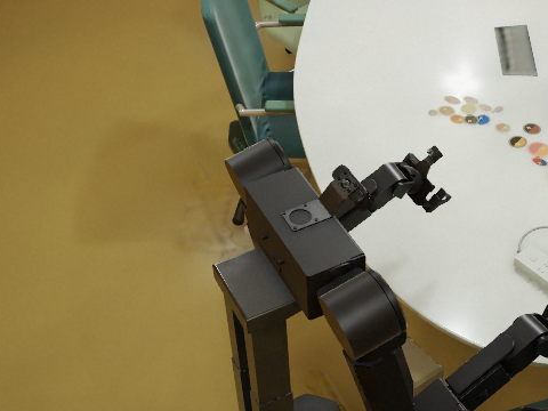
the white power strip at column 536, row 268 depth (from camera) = 2.09 metres
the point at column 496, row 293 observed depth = 2.08 metres
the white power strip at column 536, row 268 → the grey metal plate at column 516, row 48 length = 1.03 metres
